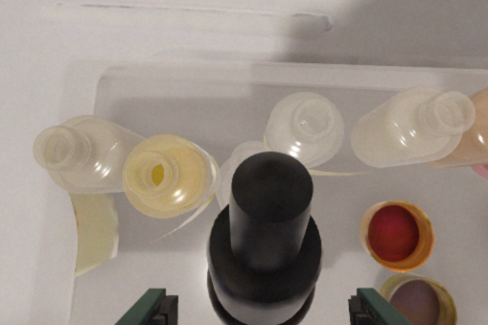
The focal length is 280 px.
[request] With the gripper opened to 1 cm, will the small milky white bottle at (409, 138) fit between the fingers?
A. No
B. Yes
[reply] A
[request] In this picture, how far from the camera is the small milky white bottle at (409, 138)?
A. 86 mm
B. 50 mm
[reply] A
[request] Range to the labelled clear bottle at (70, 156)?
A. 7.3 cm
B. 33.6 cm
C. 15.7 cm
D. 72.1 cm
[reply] A
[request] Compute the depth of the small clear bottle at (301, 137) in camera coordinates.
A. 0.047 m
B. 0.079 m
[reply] B
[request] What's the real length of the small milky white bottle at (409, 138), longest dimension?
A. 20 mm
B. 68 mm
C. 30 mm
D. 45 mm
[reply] D
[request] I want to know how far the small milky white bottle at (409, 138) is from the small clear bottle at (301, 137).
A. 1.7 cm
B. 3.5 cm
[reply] B
